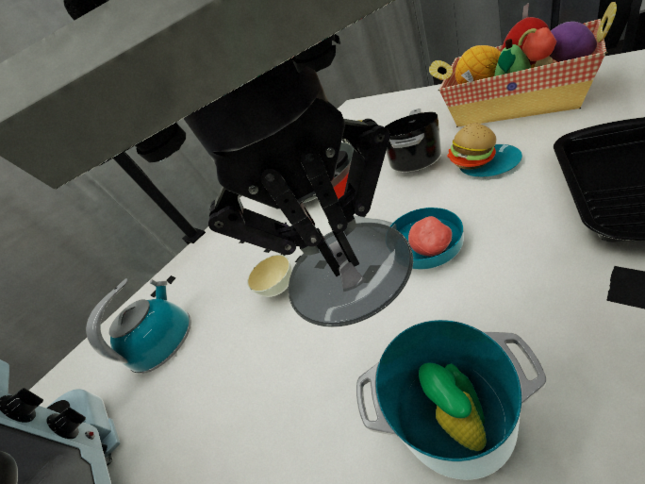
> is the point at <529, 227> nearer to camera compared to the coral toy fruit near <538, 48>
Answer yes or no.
Yes.
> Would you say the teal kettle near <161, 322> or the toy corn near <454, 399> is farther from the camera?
The teal kettle.
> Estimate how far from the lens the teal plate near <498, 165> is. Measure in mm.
Roughly 531 mm.
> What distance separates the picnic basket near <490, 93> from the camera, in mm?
Roughly 596 mm.
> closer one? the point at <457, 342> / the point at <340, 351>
The point at <457, 342>.
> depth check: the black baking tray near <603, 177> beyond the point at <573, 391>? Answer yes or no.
Yes.
